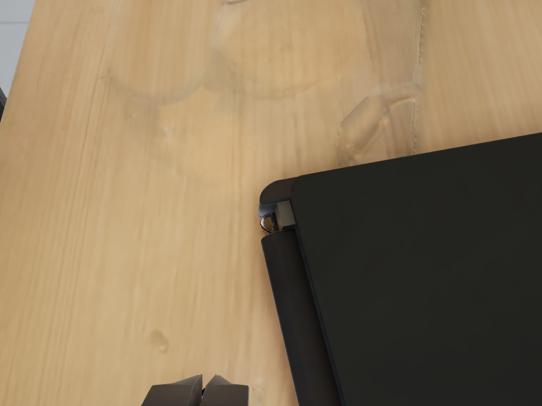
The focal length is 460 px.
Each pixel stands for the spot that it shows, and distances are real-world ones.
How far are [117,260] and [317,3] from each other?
211mm

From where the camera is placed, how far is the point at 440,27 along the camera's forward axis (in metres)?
0.305

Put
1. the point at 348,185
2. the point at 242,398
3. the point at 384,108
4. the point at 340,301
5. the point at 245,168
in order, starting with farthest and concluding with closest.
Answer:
the point at 384,108
the point at 245,168
the point at 348,185
the point at 340,301
the point at 242,398

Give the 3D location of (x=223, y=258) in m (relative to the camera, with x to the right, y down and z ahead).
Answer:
(-0.025, 0.028, 0.240)

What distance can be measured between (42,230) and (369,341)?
0.171 metres

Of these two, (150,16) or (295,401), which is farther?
(150,16)

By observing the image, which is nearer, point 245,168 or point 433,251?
point 433,251

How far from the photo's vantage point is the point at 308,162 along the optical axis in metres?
0.263

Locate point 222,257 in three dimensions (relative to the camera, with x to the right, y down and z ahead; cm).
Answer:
(-2.5, 2.8, 24.0)

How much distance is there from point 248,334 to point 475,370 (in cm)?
9.8

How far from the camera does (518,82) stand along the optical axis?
0.292m

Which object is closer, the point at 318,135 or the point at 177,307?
the point at 177,307

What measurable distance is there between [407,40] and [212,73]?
12.8cm

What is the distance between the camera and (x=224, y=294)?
0.765 ft

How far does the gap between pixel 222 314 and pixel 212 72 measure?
5.76 inches

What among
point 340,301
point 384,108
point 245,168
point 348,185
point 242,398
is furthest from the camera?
point 384,108

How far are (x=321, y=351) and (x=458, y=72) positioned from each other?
0.195 metres

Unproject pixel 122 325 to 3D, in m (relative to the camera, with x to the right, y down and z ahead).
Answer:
(-0.072, 0.059, 0.225)

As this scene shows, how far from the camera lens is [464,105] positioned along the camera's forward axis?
0.283m

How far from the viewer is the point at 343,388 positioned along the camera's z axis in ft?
0.632

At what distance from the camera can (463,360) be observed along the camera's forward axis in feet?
0.656

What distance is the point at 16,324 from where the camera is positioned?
8.72 inches

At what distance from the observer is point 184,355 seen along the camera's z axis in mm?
222
